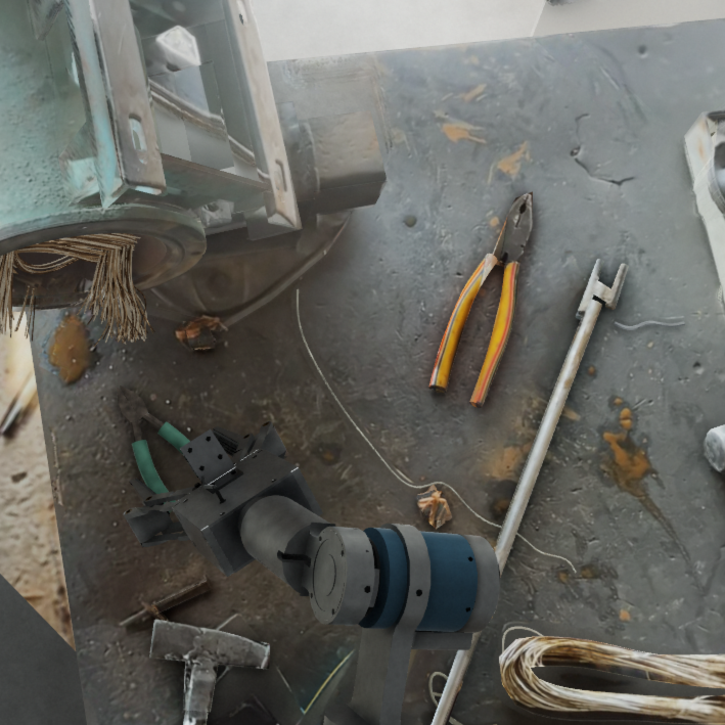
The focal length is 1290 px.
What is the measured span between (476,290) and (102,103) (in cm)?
49.7

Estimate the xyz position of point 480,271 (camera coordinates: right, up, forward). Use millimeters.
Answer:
(111, 86, 1221)

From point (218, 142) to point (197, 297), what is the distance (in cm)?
18.6

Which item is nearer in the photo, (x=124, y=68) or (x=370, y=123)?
(x=124, y=68)

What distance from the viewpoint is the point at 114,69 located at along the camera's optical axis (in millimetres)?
812

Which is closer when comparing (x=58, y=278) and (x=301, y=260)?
(x=58, y=278)

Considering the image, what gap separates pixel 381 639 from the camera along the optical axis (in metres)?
0.77

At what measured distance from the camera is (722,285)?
1.28m

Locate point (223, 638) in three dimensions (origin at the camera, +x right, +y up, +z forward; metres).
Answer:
(-0.117, -0.232, 1.083)

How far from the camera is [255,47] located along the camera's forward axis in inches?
38.59

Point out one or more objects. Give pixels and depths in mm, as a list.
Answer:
- green handled wire cutters (131, 403): 1134 mm

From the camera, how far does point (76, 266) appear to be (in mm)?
1017

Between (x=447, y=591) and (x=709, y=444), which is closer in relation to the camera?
(x=447, y=591)

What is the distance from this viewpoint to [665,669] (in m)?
1.13

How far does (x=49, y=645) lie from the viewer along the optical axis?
166.3 cm

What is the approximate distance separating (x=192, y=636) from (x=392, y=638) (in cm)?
36.0

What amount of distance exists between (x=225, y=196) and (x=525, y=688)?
1.610 ft

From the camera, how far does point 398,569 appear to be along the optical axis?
2.467ft
